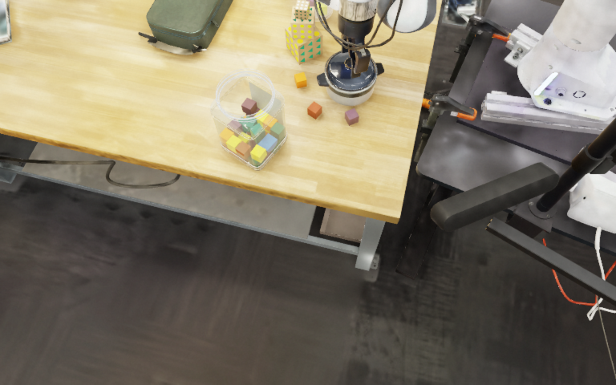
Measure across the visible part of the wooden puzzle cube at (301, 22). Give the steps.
Physical size ≈ 5.8 cm
Endpoints: (290, 22), (315, 22)
Size in pixels = 315 − 290 = 25 px
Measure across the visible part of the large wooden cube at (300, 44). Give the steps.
Physical size ≈ 9.4 cm
Endpoints: (286, 44), (322, 45)
Size in pixels = √((322 − 286)² + (45 − 44)²) = 36 px
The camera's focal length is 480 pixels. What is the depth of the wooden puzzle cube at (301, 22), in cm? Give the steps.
Depth = focal length × physical size ÷ size in pixels = 480 × 5.8 ÷ 25 = 111.4 cm
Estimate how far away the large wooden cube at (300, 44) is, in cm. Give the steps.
Depth = focal length × physical size ÷ size in pixels = 480 × 9.4 ÷ 36 = 125.3 cm
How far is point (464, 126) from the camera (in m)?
1.088
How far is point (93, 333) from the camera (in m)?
1.681
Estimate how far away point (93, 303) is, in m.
1.725
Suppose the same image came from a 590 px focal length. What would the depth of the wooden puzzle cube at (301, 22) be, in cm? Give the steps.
Depth = focal length × physical size ÷ size in pixels = 590 × 5.8 ÷ 25 = 136.9 cm
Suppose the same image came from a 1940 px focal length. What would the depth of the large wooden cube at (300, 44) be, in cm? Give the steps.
Depth = focal length × physical size ÷ size in pixels = 1940 × 9.4 ÷ 36 = 506.6 cm
